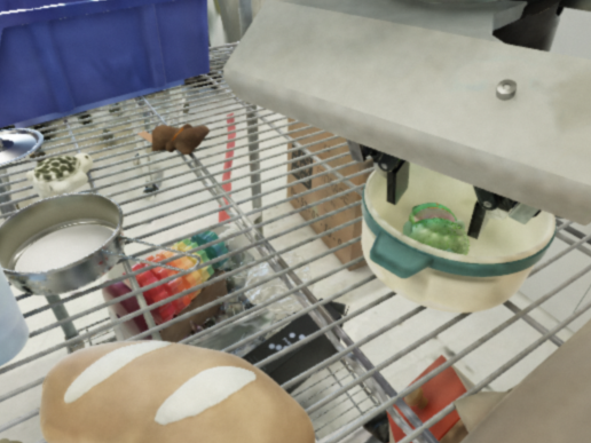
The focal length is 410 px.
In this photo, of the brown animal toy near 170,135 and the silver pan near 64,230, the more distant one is the brown animal toy.
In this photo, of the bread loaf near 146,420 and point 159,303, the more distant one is point 159,303.
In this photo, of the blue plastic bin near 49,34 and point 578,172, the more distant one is the blue plastic bin near 49,34.
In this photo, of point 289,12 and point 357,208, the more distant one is point 357,208.
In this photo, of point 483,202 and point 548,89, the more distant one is point 483,202.
